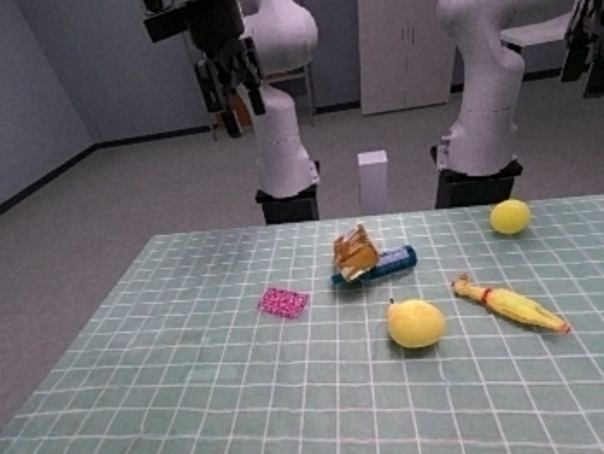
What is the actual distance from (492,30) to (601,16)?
34.0 cm

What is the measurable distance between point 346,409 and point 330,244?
383mm

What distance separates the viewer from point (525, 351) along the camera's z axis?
1.428ft

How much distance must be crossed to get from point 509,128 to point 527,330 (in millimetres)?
535

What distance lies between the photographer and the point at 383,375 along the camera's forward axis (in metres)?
0.430

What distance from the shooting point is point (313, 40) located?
78.1 centimetres

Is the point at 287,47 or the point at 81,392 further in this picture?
the point at 287,47

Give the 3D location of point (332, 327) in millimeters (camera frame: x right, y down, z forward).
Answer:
(45, 179, 519)

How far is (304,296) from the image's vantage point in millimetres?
586

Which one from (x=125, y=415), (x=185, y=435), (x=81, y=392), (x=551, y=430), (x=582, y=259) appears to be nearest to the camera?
(x=551, y=430)

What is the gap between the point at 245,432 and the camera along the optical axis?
1.254 feet

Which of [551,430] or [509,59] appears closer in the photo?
[551,430]

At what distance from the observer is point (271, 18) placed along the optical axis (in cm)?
76.3

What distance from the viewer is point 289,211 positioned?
94.7 cm

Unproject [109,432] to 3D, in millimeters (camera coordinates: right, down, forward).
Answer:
(-280, 302, 406)

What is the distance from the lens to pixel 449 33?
2.523ft

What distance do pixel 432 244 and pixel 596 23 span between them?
365mm
